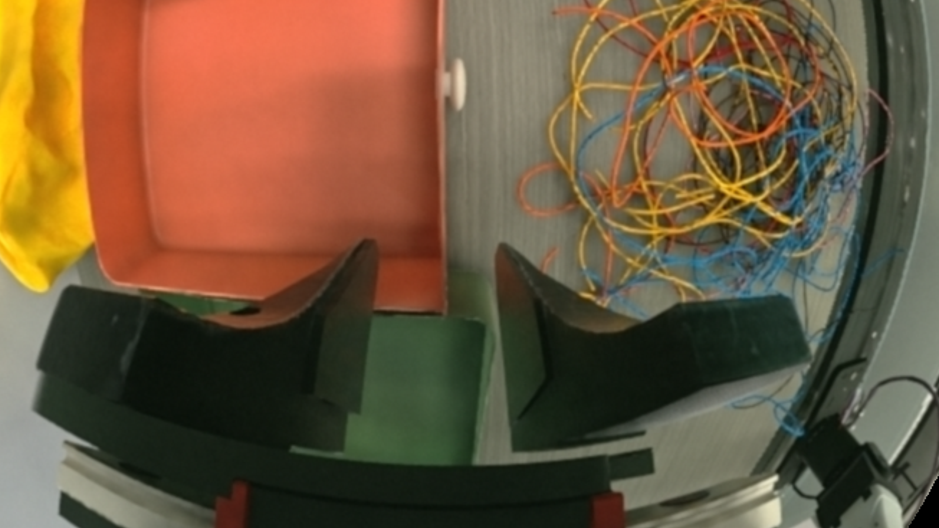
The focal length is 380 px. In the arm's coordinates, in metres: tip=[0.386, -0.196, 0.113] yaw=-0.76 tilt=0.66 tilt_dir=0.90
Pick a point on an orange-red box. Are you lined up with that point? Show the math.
Orange-red box: at (309, 110)
Spot straight below the gripper: (441, 221)
Offset right in the image ≈ -0.076 m
Offset up in the image ≈ 0.048 m
Image right, in the arm's axes = (cos(yaw), sin(yaw)) = (cos(-0.76), sin(-0.76)) = (0.725, -0.689)
Image up, in the arm's axes = (-sin(yaw), cos(yaw)) = (0.689, 0.725)
Move = offset right · image right + offset up · image up = -0.076 · (0.725, -0.689) + 0.048 · (0.689, 0.725) = (-0.022, 0.087) m
New position = tip + move = (0.386, -0.196) + (-0.022, 0.087) = (0.364, -0.109) m
Distance to move = √((-0.022)² + 0.087²) = 0.090 m
Lined up (within 0.02 m)? 0.090 ≥ 0.02, so no
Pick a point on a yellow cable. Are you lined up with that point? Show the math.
Yellow cable: at (643, 183)
Spot straight below the gripper: (441, 221)
Offset right in the image ≈ 0.110 m
Offset up in the image ≈ 0.013 m
Image right, in the arm's axes = (cos(yaw), sin(yaw)) = (cos(-0.76), sin(-0.76)) = (0.725, -0.689)
Image up, in the arm's axes = (-sin(yaw), cos(yaw)) = (0.689, 0.725)
Move = offset right · image right + offset up · image up = 0.110 · (0.725, -0.689) + 0.013 · (0.689, 0.725) = (0.089, -0.066) m
New position = tip + move = (0.386, -0.196) + (0.089, -0.066) = (0.475, -0.262) m
Distance to move = √(0.089² + (-0.066)²) = 0.111 m
Lined up (within 0.02 m)? 0.111 ≥ 0.02, so no
